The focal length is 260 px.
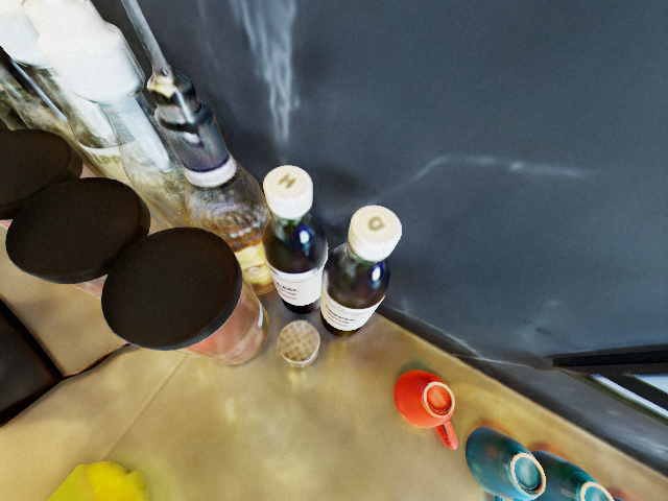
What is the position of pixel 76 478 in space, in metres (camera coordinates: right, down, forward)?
(-0.254, 0.225, 0.259)

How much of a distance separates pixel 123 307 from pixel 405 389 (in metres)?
0.29

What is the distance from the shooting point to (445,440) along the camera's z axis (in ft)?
0.98

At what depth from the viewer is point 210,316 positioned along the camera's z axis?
18.1 cm

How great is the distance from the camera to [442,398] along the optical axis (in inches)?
11.18

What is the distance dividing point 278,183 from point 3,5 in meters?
0.20

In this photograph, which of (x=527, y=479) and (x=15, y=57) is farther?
(x=527, y=479)

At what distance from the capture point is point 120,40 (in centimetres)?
16.1

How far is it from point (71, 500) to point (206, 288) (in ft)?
0.88

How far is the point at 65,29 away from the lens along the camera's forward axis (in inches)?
5.63

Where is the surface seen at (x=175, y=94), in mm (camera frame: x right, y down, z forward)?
(-86, -85, 142)

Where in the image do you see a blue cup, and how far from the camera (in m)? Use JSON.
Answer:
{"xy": [486, 453], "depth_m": 0.281}

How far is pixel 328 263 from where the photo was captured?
224 mm

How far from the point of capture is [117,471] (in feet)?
0.87

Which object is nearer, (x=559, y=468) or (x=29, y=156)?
(x=29, y=156)

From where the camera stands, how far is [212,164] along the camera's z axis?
0.18 m

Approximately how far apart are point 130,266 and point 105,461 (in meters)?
0.24
